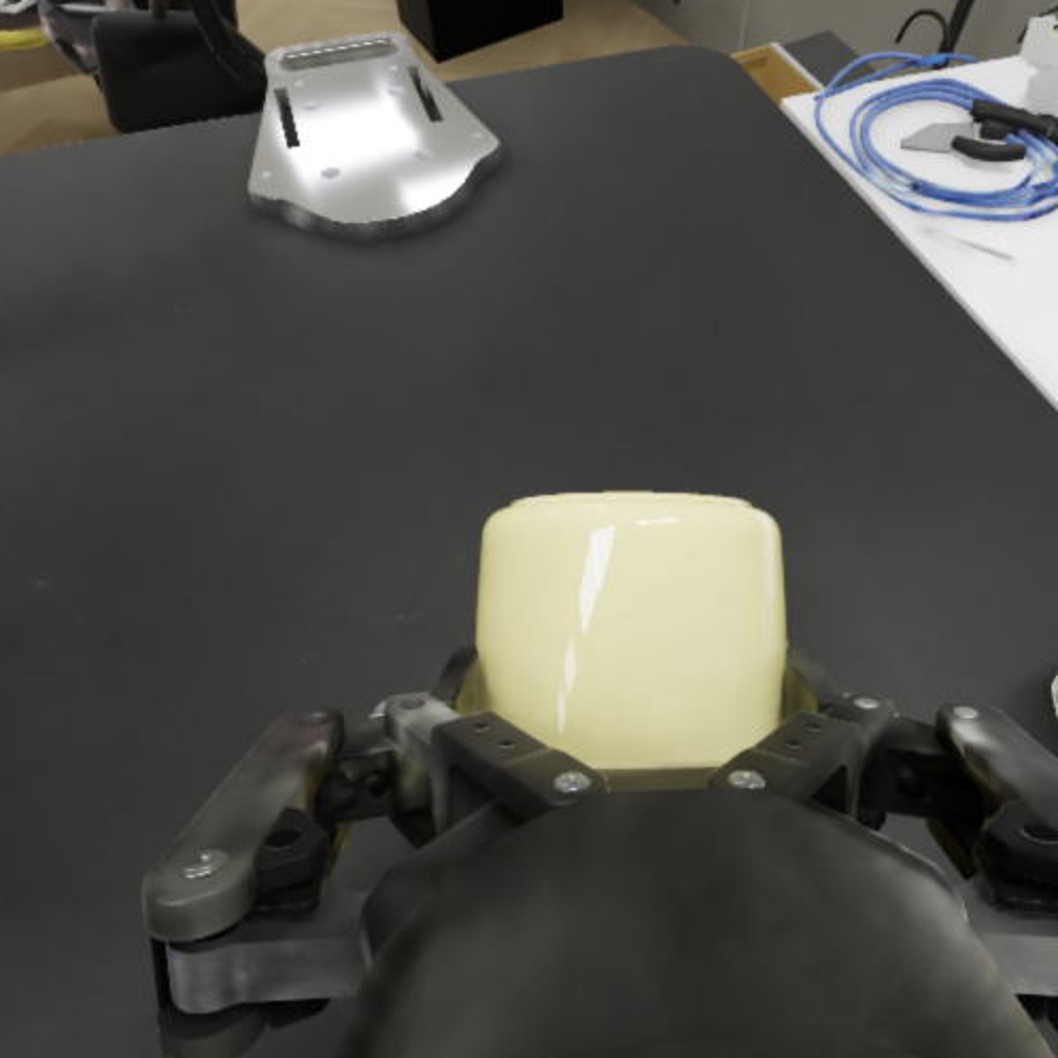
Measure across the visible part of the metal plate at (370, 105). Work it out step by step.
Real size ≈ 18.6 cm
Edge pixels: (257, 138), (495, 138)
Size in pixels = 495 − 257 = 238 px
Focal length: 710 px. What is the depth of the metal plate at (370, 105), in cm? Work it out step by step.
Depth = focal length × real size ÷ size in pixels = 710 × 18.6 ÷ 238 = 55.5 cm
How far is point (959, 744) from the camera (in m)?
0.136
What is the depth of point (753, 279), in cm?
49.9
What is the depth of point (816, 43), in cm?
114.5
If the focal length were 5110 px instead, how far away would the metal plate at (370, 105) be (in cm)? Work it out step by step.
Depth = focal length × real size ÷ size in pixels = 5110 × 18.6 ÷ 238 = 399.4 cm
